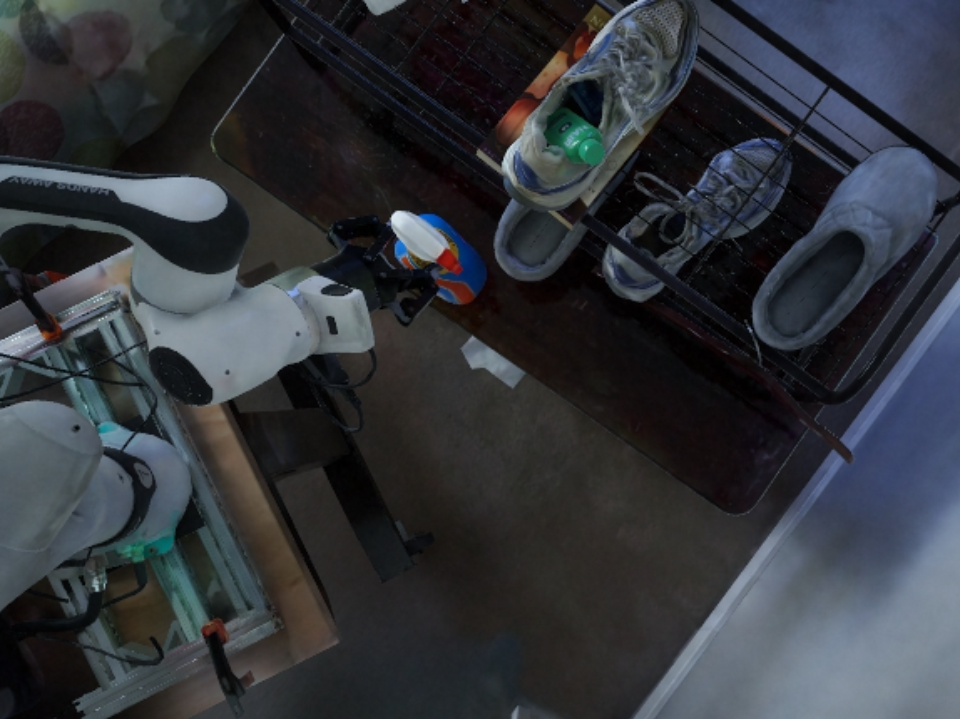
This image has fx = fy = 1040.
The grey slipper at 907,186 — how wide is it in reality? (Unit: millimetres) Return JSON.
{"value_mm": 90}
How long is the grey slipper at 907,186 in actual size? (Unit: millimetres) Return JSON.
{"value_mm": 259}
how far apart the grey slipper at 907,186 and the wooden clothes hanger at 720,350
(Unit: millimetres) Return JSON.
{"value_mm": 280}
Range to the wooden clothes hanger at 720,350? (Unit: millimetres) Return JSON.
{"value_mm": 1210}
